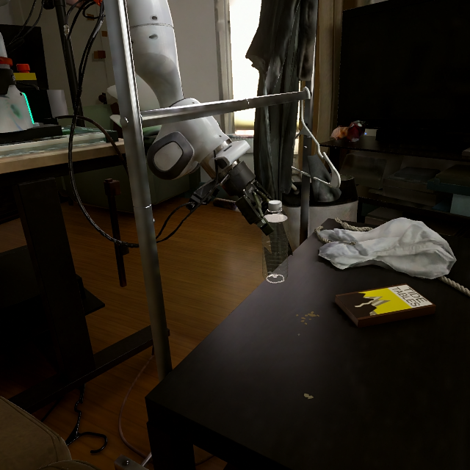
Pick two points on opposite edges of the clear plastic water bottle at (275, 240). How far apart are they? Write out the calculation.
Physical size ~ 17.3 cm
Endpoints: (275, 211), (275, 283)
Apparent size = 283 - 211 = 72 px
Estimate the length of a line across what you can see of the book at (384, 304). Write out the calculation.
Physical size ~ 17.8 cm
Endpoints: (343, 312), (426, 298)
Apparent size = sqrt((426 - 343)**2 + (312 - 298)**2) = 84 px
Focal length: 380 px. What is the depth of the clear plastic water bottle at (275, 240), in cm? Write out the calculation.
Distance from the camera = focal length * physical size / apparent size = 380 * 17.3 / 72 = 91.3 cm
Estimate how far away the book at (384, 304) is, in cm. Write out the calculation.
Distance from the camera = focal length * physical size / apparent size = 380 * 17.8 / 84 = 80.5 cm
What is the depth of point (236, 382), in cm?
60.9
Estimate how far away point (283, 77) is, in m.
0.98
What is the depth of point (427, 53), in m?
1.77
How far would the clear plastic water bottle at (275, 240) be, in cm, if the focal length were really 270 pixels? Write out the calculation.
Distance from the camera = focal length * physical size / apparent size = 270 * 17.3 / 72 = 64.9 cm
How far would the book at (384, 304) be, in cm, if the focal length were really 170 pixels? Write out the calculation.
Distance from the camera = focal length * physical size / apparent size = 170 * 17.8 / 84 = 36.0 cm
